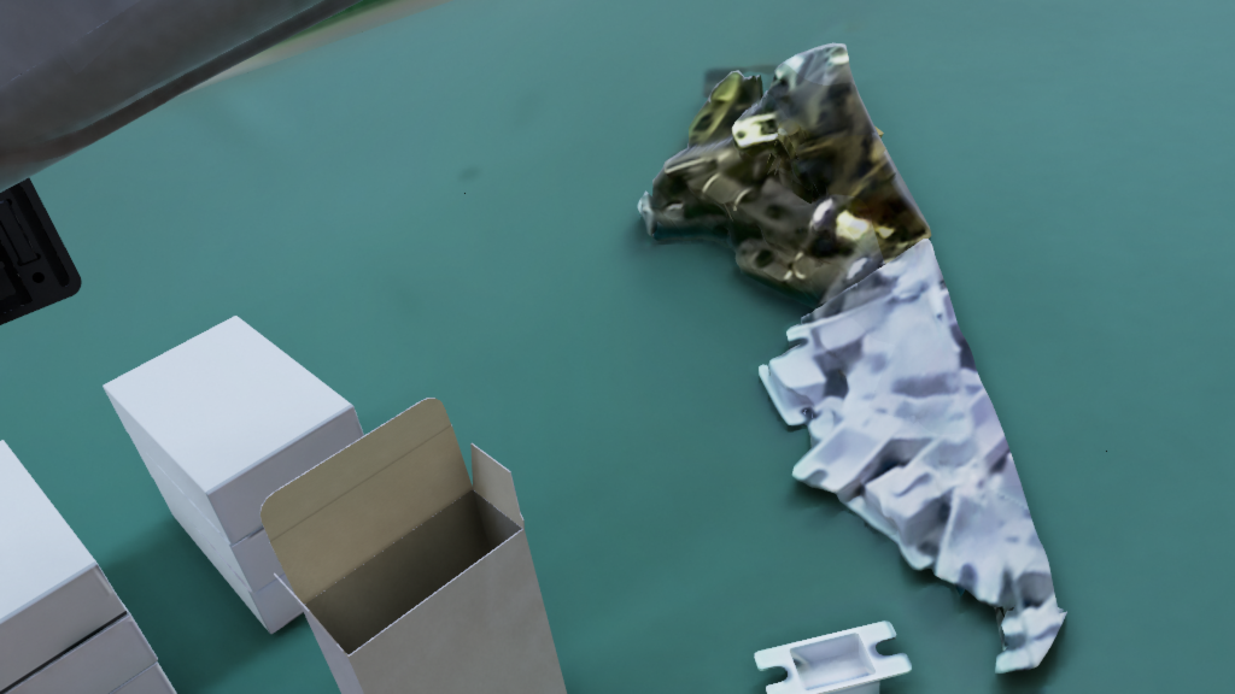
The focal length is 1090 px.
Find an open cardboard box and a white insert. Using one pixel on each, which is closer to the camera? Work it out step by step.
Open cardboard box: at (351, 542), depth ≈ 35.9 cm
White insert: at (849, 659), depth ≈ 44.1 cm
Comparison: 35.9 < 44.1
Answer: open cardboard box
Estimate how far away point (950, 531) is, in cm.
48.0
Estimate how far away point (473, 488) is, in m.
0.387
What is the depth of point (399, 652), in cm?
35.0
